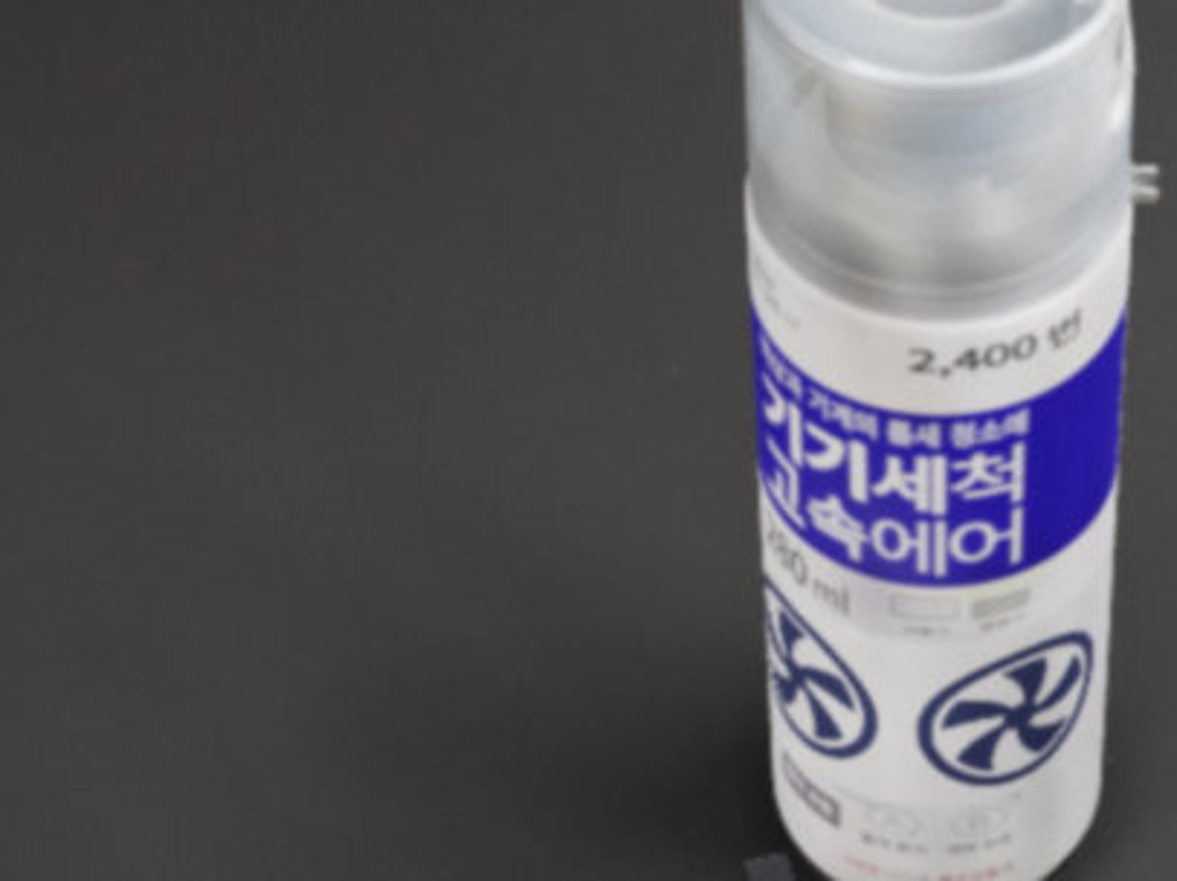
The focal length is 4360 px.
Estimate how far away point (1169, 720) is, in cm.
82.0
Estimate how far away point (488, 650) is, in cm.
82.7
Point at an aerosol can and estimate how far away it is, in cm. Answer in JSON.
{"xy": [946, 499], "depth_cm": 69.4}
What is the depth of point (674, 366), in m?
0.869
